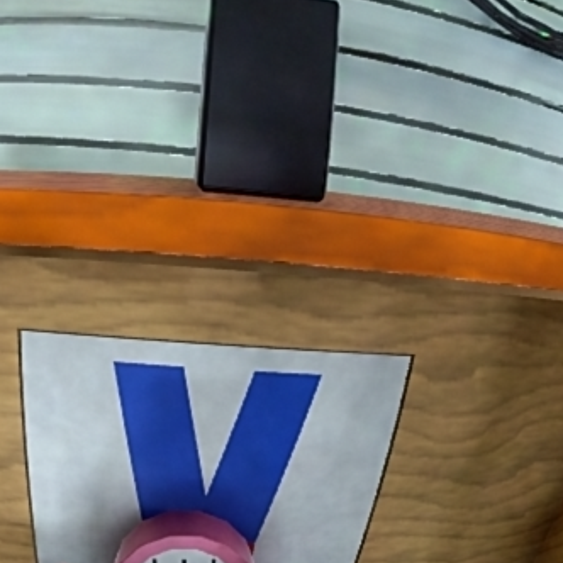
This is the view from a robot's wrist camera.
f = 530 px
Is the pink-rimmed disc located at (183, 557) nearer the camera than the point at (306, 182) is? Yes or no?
no
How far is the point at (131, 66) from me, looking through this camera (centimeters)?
approx. 22.4 centimeters
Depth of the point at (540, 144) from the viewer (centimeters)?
approx. 26.7 centimeters
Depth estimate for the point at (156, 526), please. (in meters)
approx. 0.104 meters
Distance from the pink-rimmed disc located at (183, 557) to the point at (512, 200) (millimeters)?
approx. 249 millimeters
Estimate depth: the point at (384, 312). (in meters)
approx. 0.105 meters
